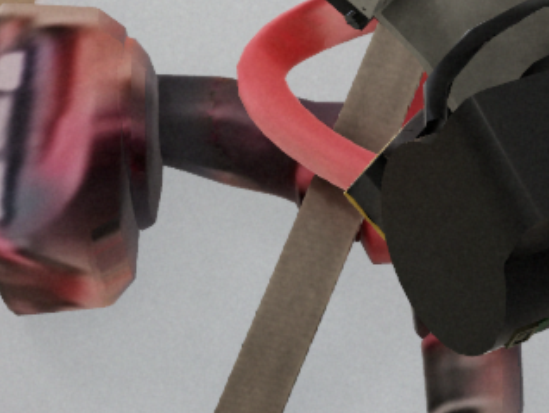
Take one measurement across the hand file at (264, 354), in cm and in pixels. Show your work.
True size ~ 2.7 cm
Edge pixels: (241, 345), (300, 369)
Apparent size = sqrt((300 - 241)**2 + (369 - 345)**2) = 64 px
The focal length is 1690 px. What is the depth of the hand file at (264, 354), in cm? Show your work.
Depth = focal length * true size / apparent size = 1690 * 2.7 / 64 = 71.3 cm
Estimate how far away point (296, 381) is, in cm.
69.9
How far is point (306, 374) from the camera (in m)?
0.731
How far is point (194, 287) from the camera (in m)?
0.748
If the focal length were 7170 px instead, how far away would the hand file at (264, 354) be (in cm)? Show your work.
Depth = focal length * true size / apparent size = 7170 * 2.7 / 64 = 302.5 cm
